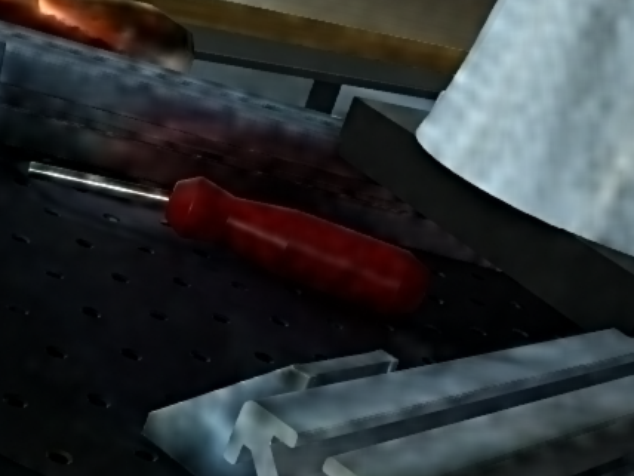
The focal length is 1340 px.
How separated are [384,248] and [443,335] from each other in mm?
42

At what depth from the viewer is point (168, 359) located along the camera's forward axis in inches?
15.37

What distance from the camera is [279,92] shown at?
208.4 cm

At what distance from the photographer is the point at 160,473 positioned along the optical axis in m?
0.326

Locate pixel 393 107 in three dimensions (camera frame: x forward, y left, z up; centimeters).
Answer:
(56.6, -3.1, 5.4)

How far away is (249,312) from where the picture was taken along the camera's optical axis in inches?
17.74

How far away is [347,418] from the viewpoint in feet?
0.980

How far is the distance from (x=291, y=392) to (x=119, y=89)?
0.244 meters

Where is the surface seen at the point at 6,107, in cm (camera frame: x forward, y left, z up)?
(51.4, 12.0, 5.1)

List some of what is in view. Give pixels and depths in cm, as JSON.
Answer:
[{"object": "screwdriver", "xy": [286, 255], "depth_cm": 48.0}]

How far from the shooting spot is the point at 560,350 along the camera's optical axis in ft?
1.320

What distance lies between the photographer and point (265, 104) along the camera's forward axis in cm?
57.2

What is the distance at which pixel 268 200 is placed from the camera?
0.563 m

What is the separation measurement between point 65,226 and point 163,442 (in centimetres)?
14.7
